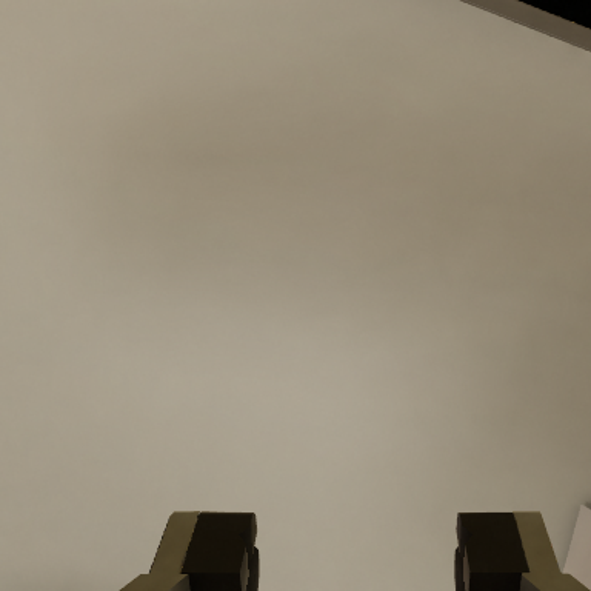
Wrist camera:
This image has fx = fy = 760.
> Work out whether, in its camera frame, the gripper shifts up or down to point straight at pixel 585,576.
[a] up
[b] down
[b]
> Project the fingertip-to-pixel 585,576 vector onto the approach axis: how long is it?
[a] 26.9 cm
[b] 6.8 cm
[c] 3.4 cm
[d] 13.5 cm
[d]
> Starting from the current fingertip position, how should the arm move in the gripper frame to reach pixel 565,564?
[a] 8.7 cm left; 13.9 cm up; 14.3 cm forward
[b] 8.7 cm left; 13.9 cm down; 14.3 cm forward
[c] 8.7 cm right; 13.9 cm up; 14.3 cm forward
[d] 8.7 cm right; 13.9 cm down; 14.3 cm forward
[d]
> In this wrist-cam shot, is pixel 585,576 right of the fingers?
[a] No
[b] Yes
[b]
